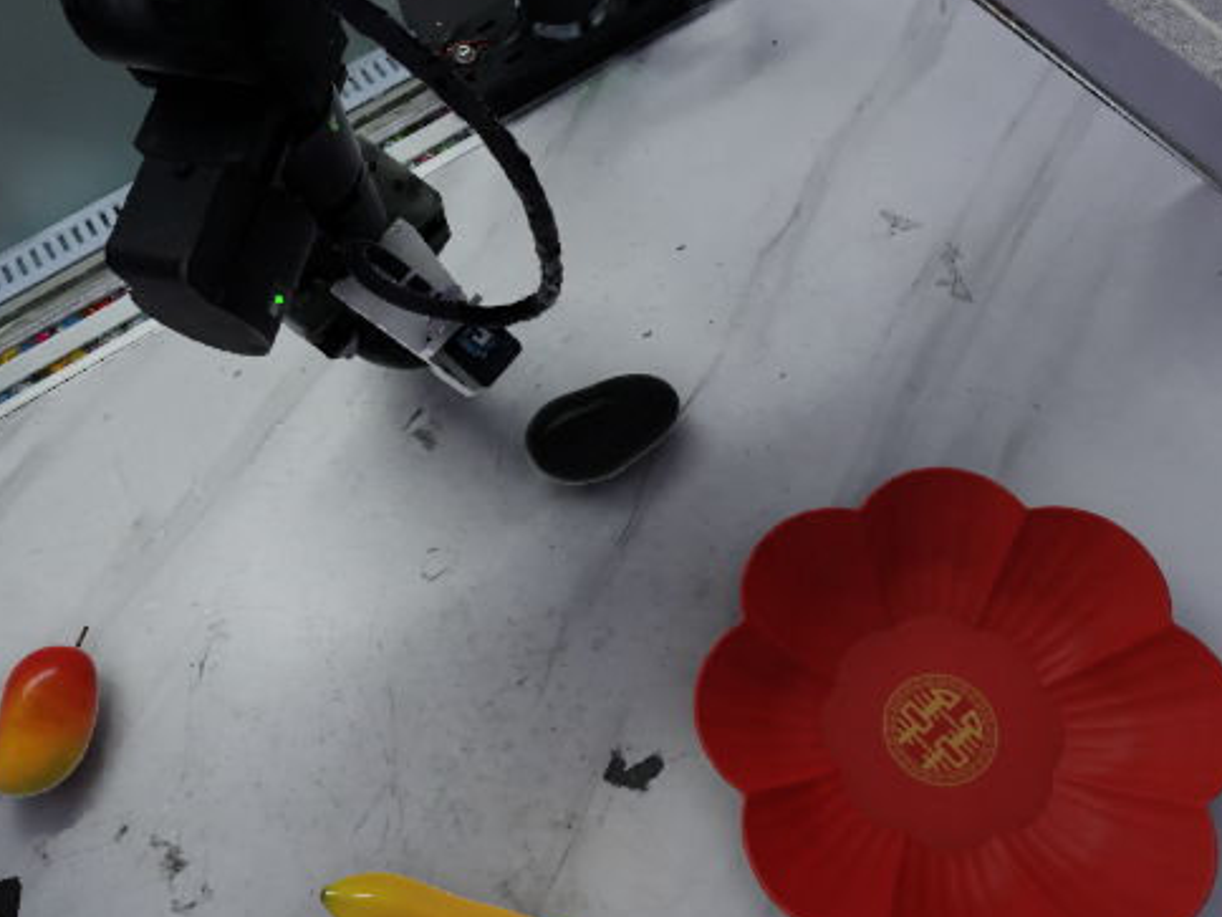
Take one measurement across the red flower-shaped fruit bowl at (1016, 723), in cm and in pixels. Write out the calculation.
Physical span ~ 24.1 cm
Edge pixels: (740, 825), (1199, 640)
Span in the image = sqrt((1199 - 740)**2 + (825 - 640)**2) = 495 px
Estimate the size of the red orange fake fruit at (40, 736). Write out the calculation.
Physical span ~ 8.1 cm
Edge pixels: (26, 795), (64, 644)
Span in the image = sqrt((64 - 26)**2 + (795 - 644)**2) = 156 px
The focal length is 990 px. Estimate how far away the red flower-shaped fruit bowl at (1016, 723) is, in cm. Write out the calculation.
Distance from the camera = focal length * physical span / span in the image = 990 * 24.1 / 495 = 48.2 cm
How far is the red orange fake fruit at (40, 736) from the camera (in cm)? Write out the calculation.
Distance from the camera = focal length * physical span / span in the image = 990 * 8.1 / 156 = 51.4 cm
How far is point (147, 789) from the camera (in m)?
0.55
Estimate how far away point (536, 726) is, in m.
0.54
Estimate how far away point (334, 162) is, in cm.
42.9
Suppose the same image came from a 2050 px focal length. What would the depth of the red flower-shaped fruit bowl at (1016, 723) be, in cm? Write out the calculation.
Distance from the camera = focal length * physical span / span in the image = 2050 * 24.1 / 495 = 99.8 cm
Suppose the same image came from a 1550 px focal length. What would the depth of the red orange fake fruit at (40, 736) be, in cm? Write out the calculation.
Distance from the camera = focal length * physical span / span in the image = 1550 * 8.1 / 156 = 80.5 cm
